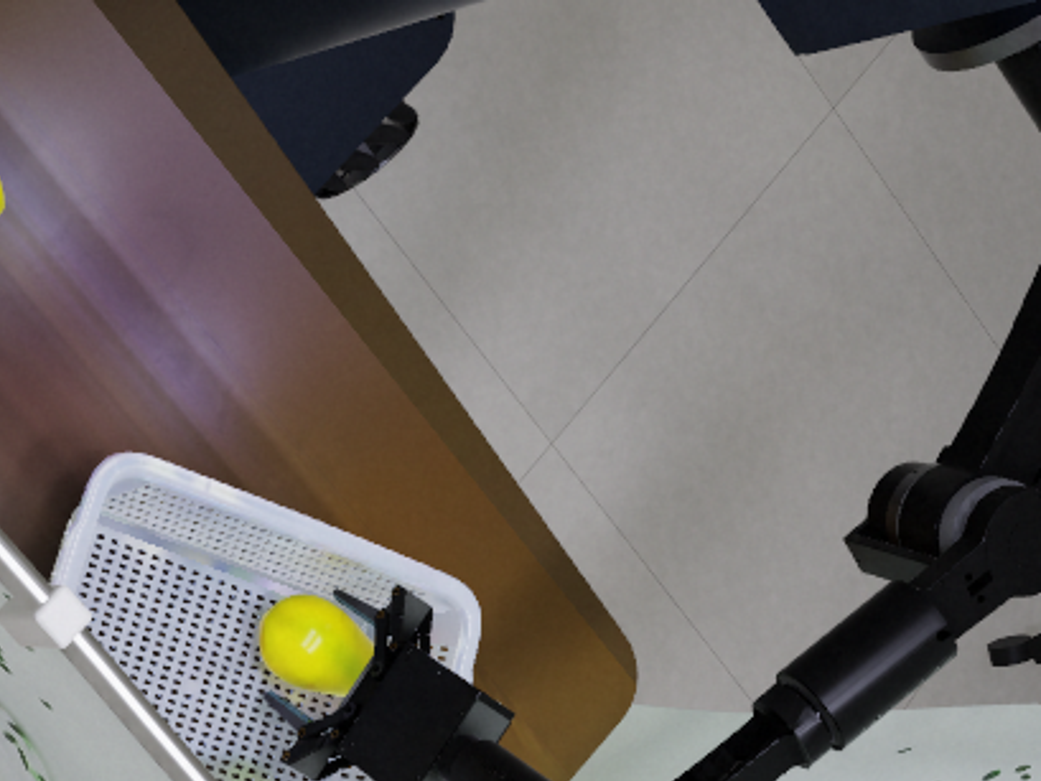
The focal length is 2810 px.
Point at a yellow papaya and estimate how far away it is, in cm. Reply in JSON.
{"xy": [293, 629], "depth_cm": 203.5}
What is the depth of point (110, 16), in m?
2.043
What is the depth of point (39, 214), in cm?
200.6
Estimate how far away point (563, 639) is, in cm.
225.0
